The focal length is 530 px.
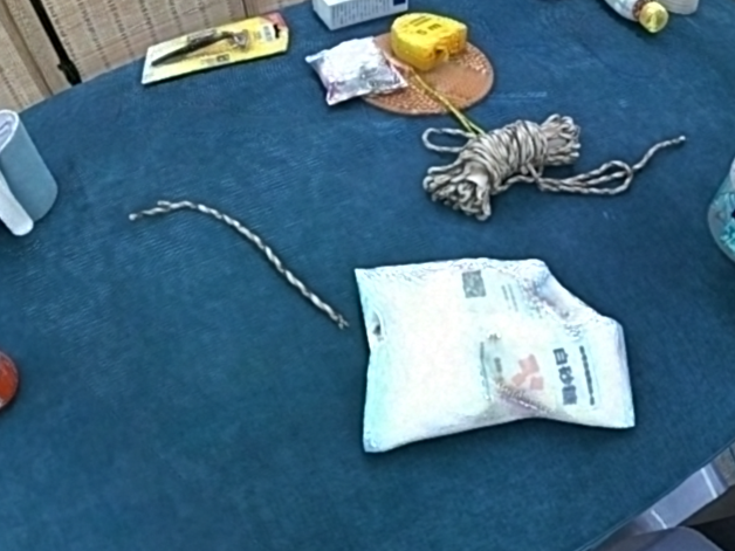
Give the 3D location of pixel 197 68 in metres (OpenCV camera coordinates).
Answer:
(-0.202, -0.250, 0.576)

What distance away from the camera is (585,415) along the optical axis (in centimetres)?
33.0

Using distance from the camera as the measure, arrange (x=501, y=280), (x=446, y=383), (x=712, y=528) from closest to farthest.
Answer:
(x=446, y=383) → (x=501, y=280) → (x=712, y=528)

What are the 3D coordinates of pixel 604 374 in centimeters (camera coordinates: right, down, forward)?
(16.7, 6.9, 34.2)

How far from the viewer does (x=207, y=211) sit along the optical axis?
1.513 ft

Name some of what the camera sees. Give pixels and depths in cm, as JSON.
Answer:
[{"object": "white plastic package", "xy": [469, 317], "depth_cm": 35.7}, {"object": "woven coaster", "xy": [471, 71], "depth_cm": 54.8}, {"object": "cup", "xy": [2, 178], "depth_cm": 39.9}]

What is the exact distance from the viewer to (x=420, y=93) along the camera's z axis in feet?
1.737

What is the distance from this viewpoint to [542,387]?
1.100 feet

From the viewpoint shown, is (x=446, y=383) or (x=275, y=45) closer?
(x=446, y=383)

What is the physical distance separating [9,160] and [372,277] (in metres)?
0.356

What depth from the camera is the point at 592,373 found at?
13.29 inches

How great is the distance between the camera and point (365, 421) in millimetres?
341

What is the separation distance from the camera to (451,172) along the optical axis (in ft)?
1.489

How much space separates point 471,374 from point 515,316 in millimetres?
55

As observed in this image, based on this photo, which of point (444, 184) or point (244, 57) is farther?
point (244, 57)

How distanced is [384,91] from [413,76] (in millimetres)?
47

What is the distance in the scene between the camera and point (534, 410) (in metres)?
0.338

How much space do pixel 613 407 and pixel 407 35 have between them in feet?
1.395
